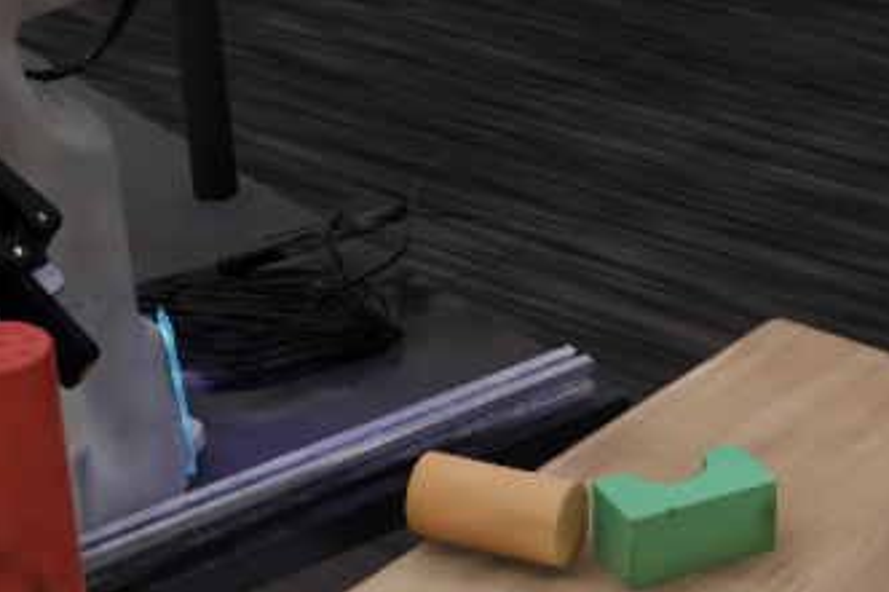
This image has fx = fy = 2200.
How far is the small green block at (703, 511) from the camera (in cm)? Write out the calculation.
True span ≈ 8.5 cm
Edges: (594, 542), (776, 492)
Span in the image = sqrt((776 - 594)^2 + (542 - 492)^2) = 189 px
Distance from the camera = focal length * true span / span in the image = 2200 * 8.5 / 189 = 98.9 cm
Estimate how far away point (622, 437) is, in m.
1.102
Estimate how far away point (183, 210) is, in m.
1.623
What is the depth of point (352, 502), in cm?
126.1
